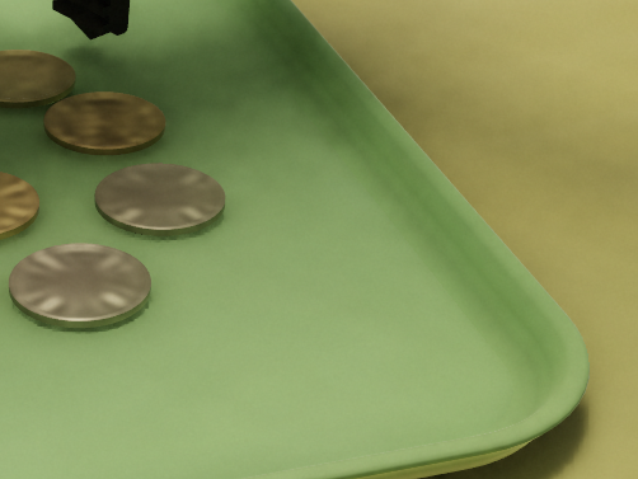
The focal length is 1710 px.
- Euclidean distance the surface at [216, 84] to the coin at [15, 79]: 4 cm
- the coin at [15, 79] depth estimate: 35 cm
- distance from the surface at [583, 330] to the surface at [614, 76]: 10 cm
